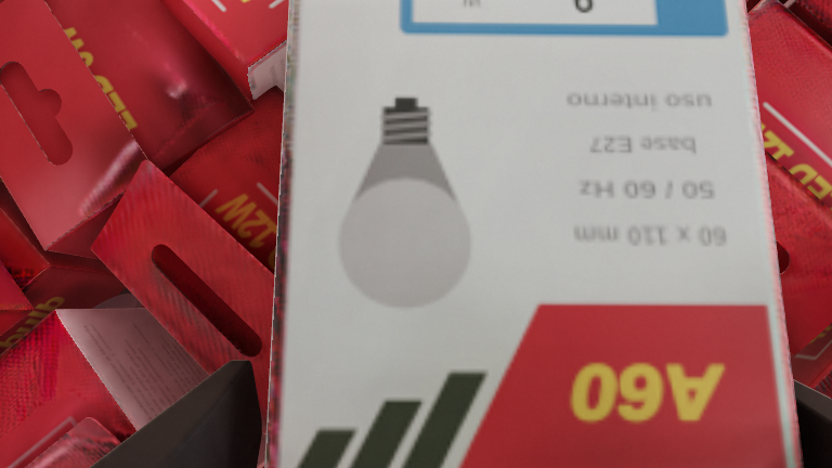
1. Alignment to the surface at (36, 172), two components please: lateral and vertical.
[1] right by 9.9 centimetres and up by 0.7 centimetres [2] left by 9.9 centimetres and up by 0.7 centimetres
2
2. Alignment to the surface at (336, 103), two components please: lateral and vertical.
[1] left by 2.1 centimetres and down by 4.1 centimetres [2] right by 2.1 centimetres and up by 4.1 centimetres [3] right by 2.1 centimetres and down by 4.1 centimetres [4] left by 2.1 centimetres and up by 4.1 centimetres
4
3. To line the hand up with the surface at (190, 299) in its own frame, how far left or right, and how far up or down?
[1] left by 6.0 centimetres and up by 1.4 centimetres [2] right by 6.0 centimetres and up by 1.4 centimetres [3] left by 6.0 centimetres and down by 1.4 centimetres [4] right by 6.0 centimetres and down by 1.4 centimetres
3
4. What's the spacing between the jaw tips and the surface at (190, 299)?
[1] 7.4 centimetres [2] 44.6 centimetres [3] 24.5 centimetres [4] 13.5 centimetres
1
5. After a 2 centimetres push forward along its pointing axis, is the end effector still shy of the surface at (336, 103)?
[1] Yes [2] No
2
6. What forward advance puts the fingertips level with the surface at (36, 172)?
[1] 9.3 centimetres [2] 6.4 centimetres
2
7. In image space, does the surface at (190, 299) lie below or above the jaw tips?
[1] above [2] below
1
